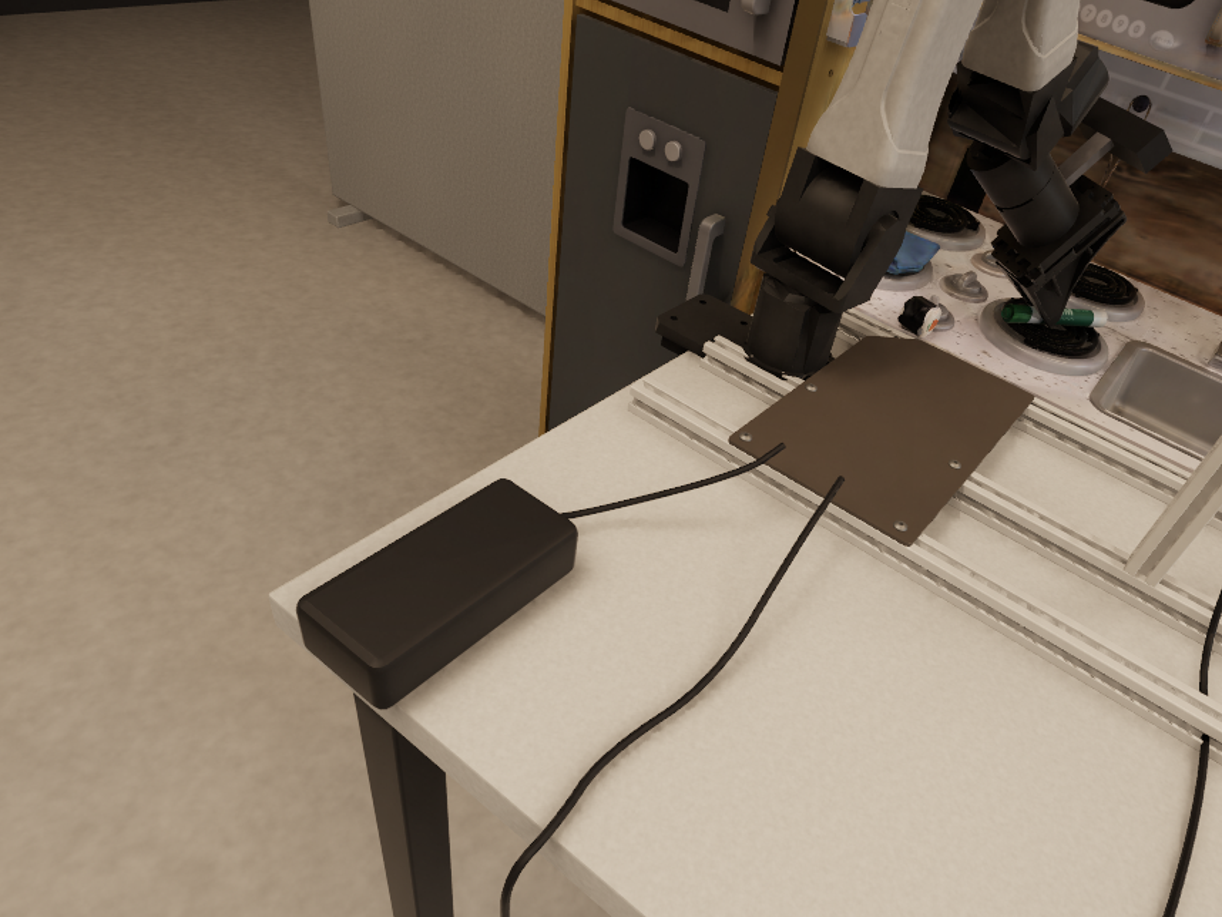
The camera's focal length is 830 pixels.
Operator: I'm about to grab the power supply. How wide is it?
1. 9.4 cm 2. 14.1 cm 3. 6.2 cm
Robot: 3. 6.2 cm
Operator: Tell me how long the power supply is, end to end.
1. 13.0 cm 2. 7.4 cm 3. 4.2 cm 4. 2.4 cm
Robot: 1. 13.0 cm
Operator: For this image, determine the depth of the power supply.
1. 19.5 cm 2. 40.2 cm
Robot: 2. 40.2 cm
